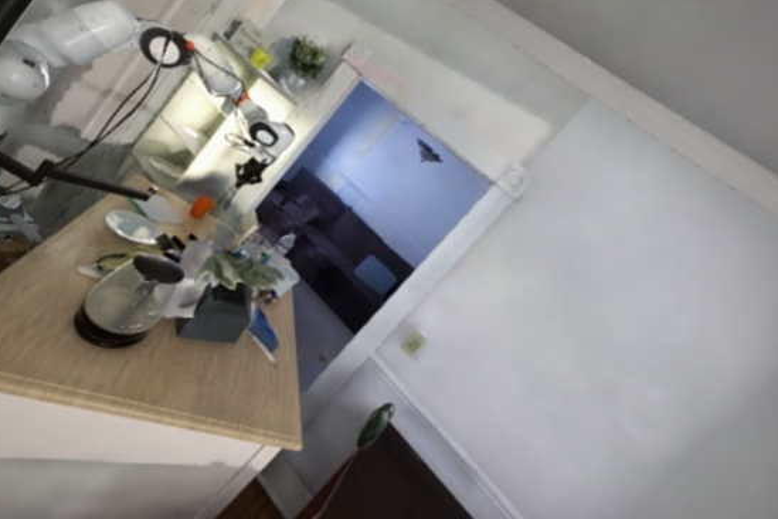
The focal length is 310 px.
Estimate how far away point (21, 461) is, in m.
0.68
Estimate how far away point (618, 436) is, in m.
1.27
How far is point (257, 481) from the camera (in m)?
1.61
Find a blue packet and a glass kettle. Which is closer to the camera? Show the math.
Blue packet: pixel (257, 321), depth ≈ 110.7 cm
Glass kettle: pixel (146, 295), depth ≈ 72.4 cm
Comparison: 72.4 < 110.7
Closer to the camera: glass kettle
